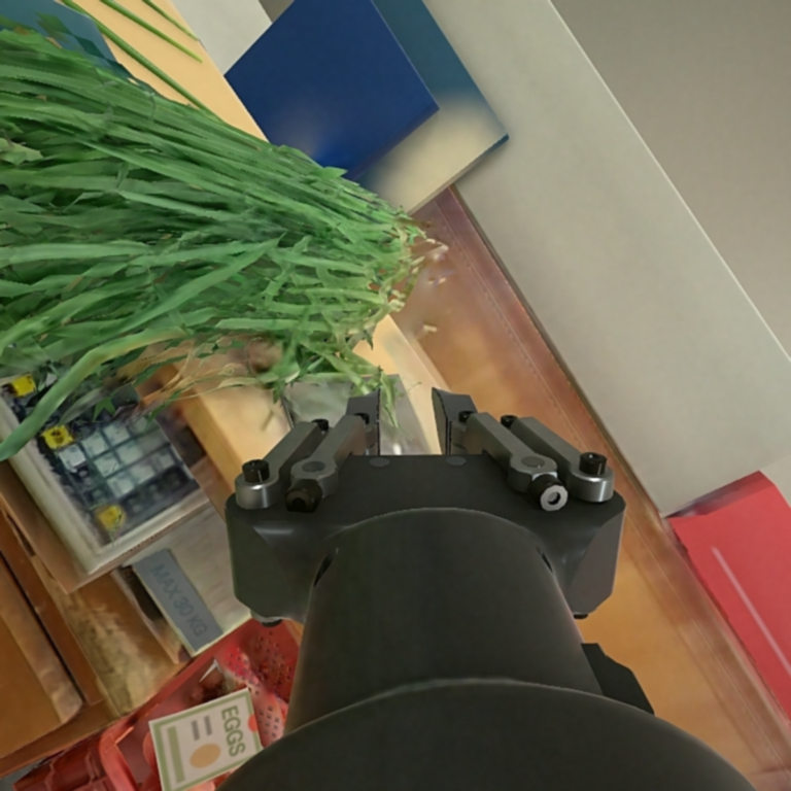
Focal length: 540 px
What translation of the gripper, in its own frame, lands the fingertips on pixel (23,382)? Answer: 0.253 m left; 0.033 m down; 0.127 m forward
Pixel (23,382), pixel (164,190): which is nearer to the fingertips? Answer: pixel (164,190)
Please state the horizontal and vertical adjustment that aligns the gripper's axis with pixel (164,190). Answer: 0.117 m left; 0.086 m up
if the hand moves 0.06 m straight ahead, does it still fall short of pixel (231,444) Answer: nope
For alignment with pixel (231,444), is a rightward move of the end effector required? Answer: nope
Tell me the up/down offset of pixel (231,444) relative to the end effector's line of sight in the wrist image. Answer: 0.042 m down
